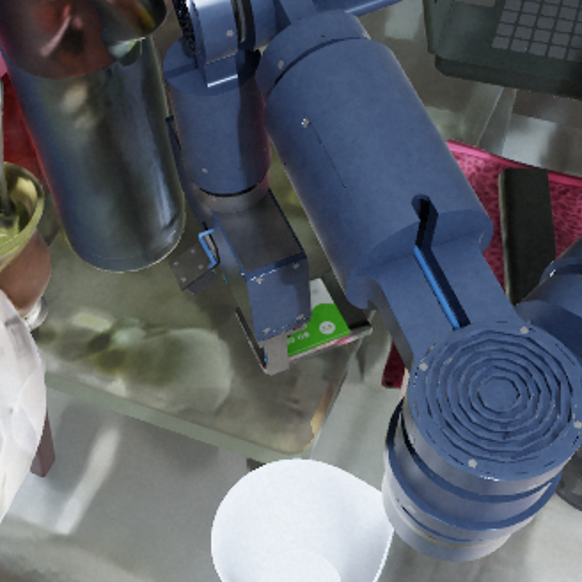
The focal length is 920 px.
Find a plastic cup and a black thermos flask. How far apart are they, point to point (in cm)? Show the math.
Plastic cup: at (307, 563), depth ~ 69.5 cm
Black thermos flask: at (107, 137), depth ~ 70.4 cm
Offset in the image plane ~ 35.7 cm
Depth offset = 70.4 - 69.5 = 0.9 cm
Total distance = sqrt(offset in the image plane**2 + depth offset**2) = sqrt(35.7**2 + 0.9**2) = 35.7 cm
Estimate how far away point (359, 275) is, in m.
0.410
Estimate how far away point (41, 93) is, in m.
0.669
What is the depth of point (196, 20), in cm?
47.9
